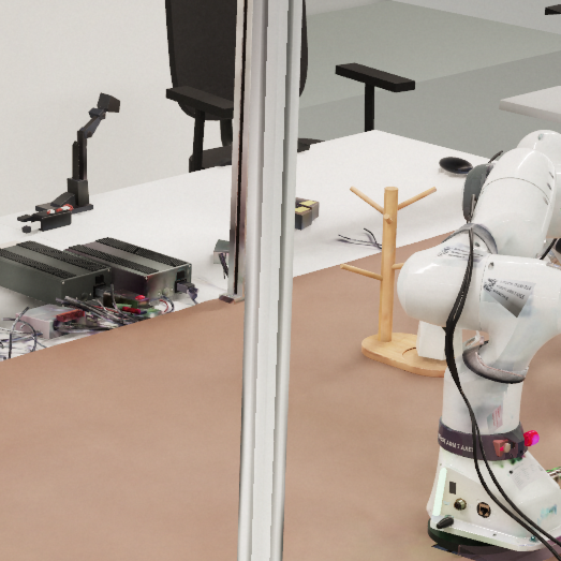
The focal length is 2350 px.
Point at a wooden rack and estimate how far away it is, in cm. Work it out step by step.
Pixel: (400, 354)
Edge pixels: (385, 186), (396, 367)
Span in pixels = √((396 - 385)² + (367 - 186)²) = 181 px
Real span ≈ 31.5 cm
Depth = focal length · real span / span in pixels = 2350 · 31.5 / 181 = 409.0 cm
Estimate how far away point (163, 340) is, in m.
4.180
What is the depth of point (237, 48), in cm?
425.6
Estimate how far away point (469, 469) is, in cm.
332.8
